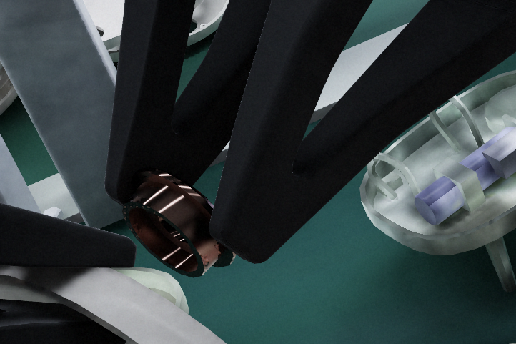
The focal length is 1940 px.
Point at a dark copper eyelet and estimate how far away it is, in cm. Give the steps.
Position in the image: (155, 217)
Edge pixels: (134, 190), (228, 265)
Apparent size = √((228 - 134)² + (265 - 190)²) = 120 px
Real size ≈ 2.0 cm
Depth = focal length · real size / apparent size = 1940 · 2.0 / 120 = 32.3 cm
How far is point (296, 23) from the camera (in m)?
0.298
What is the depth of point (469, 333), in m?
0.753
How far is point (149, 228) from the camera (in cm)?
31.9
